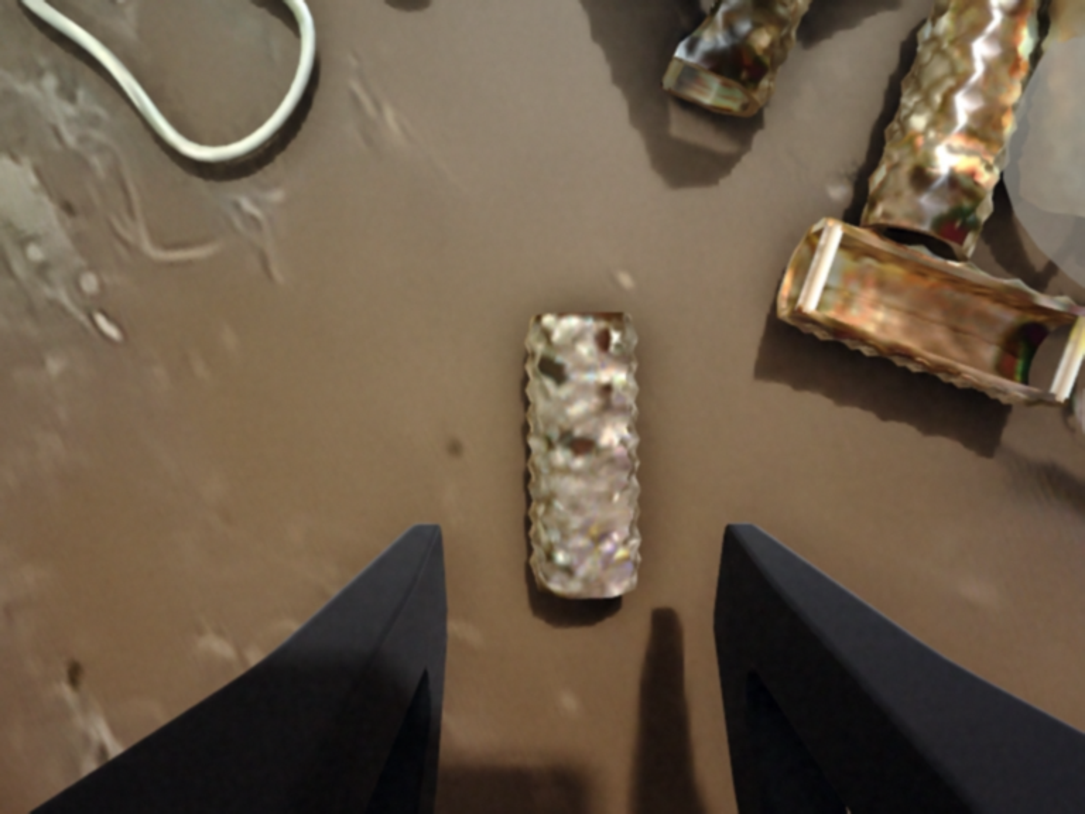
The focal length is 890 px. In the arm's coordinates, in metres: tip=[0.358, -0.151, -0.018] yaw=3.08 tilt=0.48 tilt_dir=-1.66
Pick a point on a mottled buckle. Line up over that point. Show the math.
Mottled buckle: pixel (567, 510)
Where the gripper would land: (575, 547)
Gap right in the image ≈ 0.000 m
Gap up in the image ≈ 0.004 m
Image right, in the arm's axes = (cos(yaw), sin(yaw)) = (cos(3.08), sin(3.08)) = (-0.998, 0.062)
Image up, in the arm's axes = (-sin(yaw), cos(yaw)) = (-0.062, -0.998)
Move = gap right × image right + gap up × image up = 0.000 × (-0.998, 0.062) + 0.004 × (-0.062, -0.998) = (0.000, -0.004) m
New position = tip + move = (0.358, -0.151) + (0.000, -0.004) = (0.358, -0.155) m
Distance to move = √(0.000² + (-0.004)²) = 0.004 m
Lined up before the move (within 0.02 m)? 0.004 < 0.02, so yes
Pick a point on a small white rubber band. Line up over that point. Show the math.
Small white rubber band: pixel (263, 130)
Where the gripper would land: (575, 547)
Gap right in the image ≈ -0.039 m
Gap up in the image ≈ 0.052 m
Image right, in the arm's axes = (cos(yaw), sin(yaw)) = (cos(3.08), sin(3.08)) = (-0.998, 0.062)
Image up, in the arm's axes = (-sin(yaw), cos(yaw)) = (-0.062, -0.998)
Move = gap right × image right + gap up × image up = -0.039 × (-0.998, 0.062) + 0.052 × (-0.062, -0.998) = (0.036, -0.054) m
New position = tip + move = (0.358, -0.151) + (0.036, -0.054) = (0.394, -0.205) m
Distance to move = √(0.036² + (-0.054)²) = 0.065 m
Lined up before the move (within 0.02 m)? 0.065 ≥ 0.02, so no
